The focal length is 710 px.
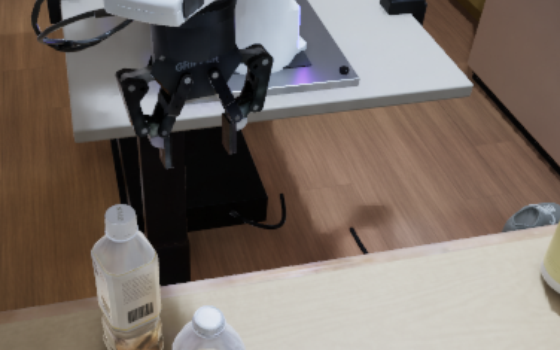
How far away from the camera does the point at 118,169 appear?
2048 mm

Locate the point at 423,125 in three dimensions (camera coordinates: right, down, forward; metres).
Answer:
(0.484, -0.169, 2.486)

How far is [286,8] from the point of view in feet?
3.606

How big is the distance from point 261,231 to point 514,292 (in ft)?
3.820

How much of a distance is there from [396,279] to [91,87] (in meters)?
0.551

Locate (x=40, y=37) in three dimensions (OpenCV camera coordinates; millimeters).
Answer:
(-207, -119, 593)

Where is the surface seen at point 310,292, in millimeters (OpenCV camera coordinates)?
(37, 148, 903)

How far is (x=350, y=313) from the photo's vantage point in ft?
2.899

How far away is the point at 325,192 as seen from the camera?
2189 millimetres

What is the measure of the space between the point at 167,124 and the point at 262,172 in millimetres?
1612

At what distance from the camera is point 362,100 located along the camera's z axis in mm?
1132

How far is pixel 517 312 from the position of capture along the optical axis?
908 millimetres

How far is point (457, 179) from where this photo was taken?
228.2 centimetres

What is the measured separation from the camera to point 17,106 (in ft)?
7.914

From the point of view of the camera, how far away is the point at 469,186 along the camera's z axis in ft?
7.413
